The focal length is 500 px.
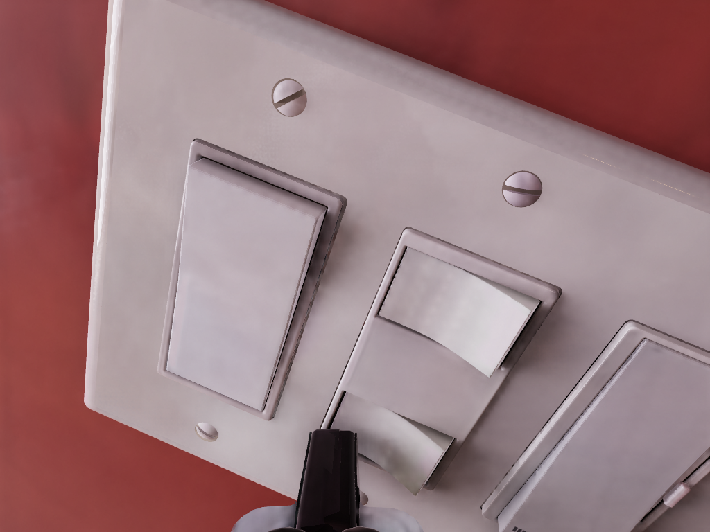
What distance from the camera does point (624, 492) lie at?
4.33 inches

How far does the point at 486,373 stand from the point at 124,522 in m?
0.16

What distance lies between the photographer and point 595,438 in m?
0.11

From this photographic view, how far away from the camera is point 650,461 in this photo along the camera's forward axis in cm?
10.6

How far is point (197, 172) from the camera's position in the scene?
0.316 feet

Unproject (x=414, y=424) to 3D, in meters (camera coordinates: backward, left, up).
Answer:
(-0.118, -0.014, -0.038)

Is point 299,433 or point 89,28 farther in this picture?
point 299,433

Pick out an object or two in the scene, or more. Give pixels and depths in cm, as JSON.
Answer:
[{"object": "light switch", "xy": [218, 298], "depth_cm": 11.4}]

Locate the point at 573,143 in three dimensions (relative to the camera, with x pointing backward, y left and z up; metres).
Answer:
(-0.084, -0.037, 0.021)

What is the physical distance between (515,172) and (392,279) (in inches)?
1.27

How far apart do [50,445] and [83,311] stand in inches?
2.65

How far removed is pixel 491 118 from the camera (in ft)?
0.28

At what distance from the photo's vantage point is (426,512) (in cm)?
13.3

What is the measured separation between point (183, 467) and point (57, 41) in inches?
4.99

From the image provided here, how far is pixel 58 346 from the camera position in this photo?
0.493 feet

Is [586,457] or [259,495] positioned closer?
[586,457]

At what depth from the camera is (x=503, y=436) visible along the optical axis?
115 millimetres
